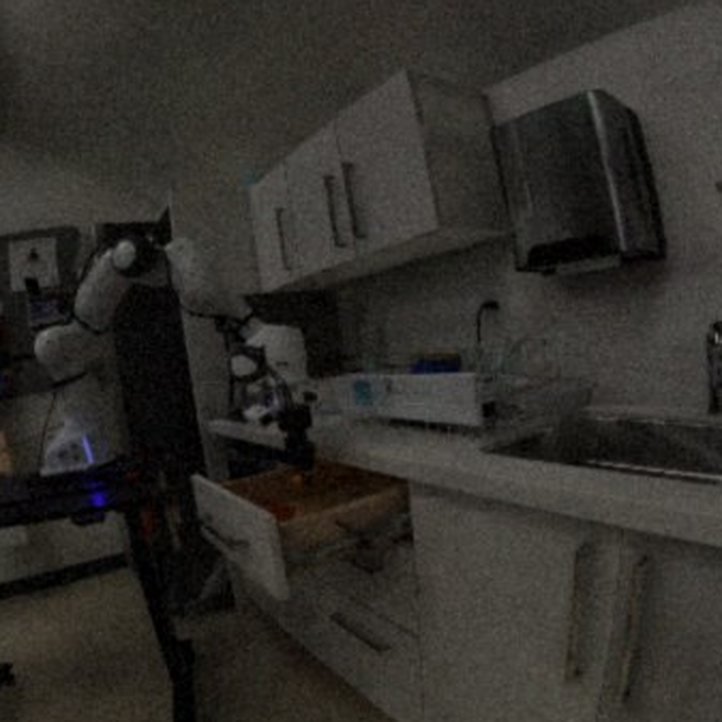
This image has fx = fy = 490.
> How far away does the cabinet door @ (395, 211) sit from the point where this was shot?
Approximately 4.2 ft.
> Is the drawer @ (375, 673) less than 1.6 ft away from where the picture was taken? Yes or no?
No.
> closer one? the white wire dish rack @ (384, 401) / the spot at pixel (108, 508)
The spot at pixel (108, 508).
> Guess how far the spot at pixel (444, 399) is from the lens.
Approximately 3.3 ft.
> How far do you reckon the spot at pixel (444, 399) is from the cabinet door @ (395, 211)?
Approximately 1.8 ft.
